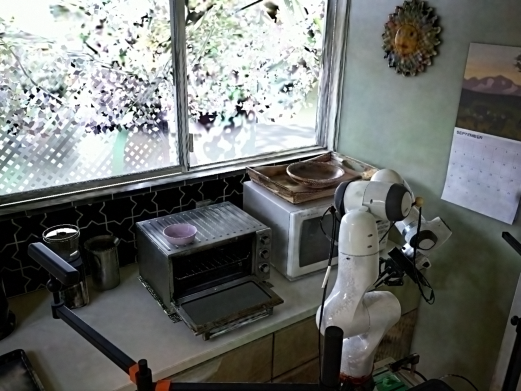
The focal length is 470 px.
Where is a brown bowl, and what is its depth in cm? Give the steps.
Position in the image: (327, 172)
Edges: (288, 174), (344, 174)
Size in the image = 344 - 288 = 56 px
True size: about 23.7 cm
Depth = focal length * true size / size in the image = 470 * 23.7 / 56 = 198.9 cm
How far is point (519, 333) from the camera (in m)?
1.245
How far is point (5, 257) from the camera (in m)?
1.677
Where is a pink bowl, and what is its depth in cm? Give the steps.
Position in the image: (175, 236)
Edges: (164, 234), (195, 234)
Size in the image = 195 - 164 = 31 px
True size: about 10.6 cm
Depth = focal length * true size / size in the image = 470 * 10.6 / 31 = 160.7 cm
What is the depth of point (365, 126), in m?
2.229
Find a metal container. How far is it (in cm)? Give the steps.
Position in the image: (107, 245)
Edges: (101, 235), (102, 290)
Size in the image = sqrt((102 - 101)^2 + (290 - 235)^2) = 55 px
True size: about 21.2 cm
Depth = focal length * true size / size in the image = 470 * 21.2 / 55 = 181.2 cm
